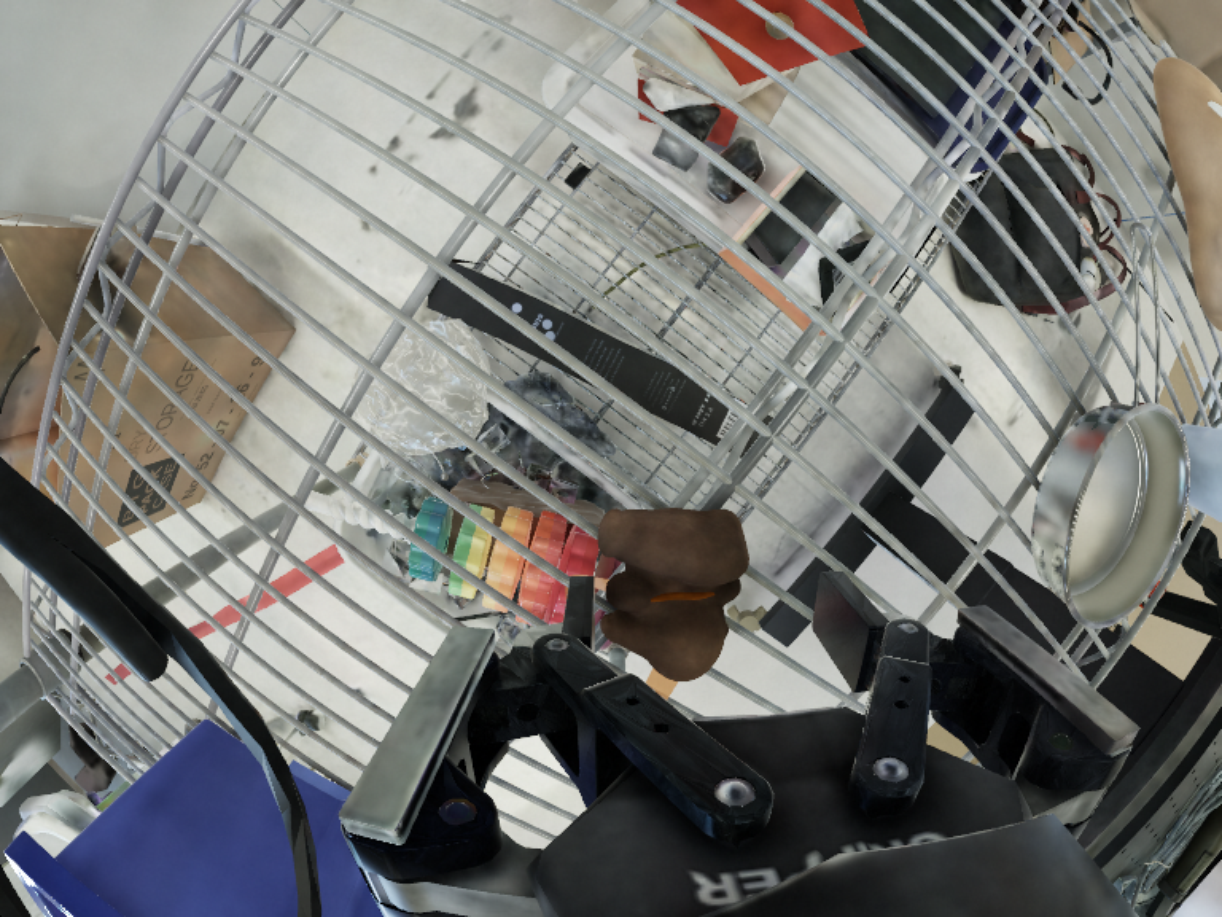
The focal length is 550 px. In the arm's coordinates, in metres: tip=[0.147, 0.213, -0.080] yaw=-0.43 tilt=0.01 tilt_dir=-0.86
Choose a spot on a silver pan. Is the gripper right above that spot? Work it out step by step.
Silver pan: at (1130, 502)
Where the gripper would land: (699, 578)
Error right in the picture ≈ 0.220 m
Error up in the picture ≈ 0.022 m
Picture right, in the arm's axes = (cos(yaw), sin(yaw)) = (cos(-0.43), sin(-0.43)) = (0.909, -0.417)
Picture up, in the arm's axes = (-sin(yaw), cos(yaw)) = (0.417, 0.909)
Move = error right × picture right + error up × picture up = 0.220 × (0.909, -0.417) + 0.022 × (0.417, 0.909) = (0.209, -0.072) m
Goal = tip + move = (0.147, 0.213) + (0.209, -0.072) = (0.356, 0.141) m
Distance to move = √(0.209² + (-0.072)²) = 0.221 m
Lined up (within 0.02 m)? 0.221 ≥ 0.02, so no
